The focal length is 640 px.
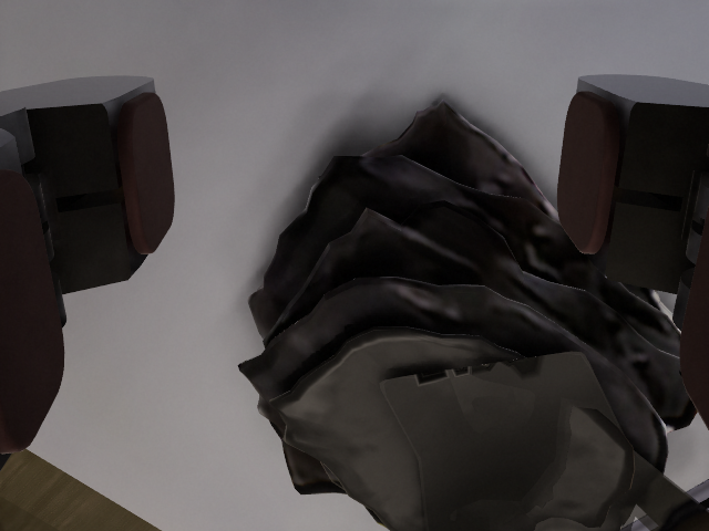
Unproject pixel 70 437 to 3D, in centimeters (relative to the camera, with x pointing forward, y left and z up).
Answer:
(41.1, 18.2, -11.0)

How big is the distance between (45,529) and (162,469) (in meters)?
1.48

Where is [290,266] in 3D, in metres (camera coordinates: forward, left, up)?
(0.301, 0.030, 0.000)

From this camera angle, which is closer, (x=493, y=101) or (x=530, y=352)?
(x=530, y=352)

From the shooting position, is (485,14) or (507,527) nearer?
(485,14)

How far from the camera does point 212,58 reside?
29.2 cm

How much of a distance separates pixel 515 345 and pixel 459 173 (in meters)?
0.08

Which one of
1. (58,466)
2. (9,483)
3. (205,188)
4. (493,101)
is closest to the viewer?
(493,101)

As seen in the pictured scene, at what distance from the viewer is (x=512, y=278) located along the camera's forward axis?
0.28 m

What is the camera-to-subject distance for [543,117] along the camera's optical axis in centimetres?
29.5

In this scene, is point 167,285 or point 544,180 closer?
point 544,180

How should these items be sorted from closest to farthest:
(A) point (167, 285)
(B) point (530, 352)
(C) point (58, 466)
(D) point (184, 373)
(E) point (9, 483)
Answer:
(B) point (530, 352), (A) point (167, 285), (D) point (184, 373), (C) point (58, 466), (E) point (9, 483)

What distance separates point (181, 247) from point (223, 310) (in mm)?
43

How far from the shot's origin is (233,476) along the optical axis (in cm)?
41.8

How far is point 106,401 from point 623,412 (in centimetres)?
29.3

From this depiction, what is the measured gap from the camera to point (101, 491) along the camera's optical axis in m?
0.43

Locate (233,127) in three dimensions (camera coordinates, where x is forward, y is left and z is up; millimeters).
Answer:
(307, 58, 66)

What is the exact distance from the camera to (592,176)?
0.12 meters

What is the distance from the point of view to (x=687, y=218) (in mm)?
109

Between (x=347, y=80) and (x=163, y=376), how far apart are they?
0.21 m

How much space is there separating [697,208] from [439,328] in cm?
17.1

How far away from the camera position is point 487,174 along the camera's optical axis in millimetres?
291

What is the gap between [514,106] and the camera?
29.4cm
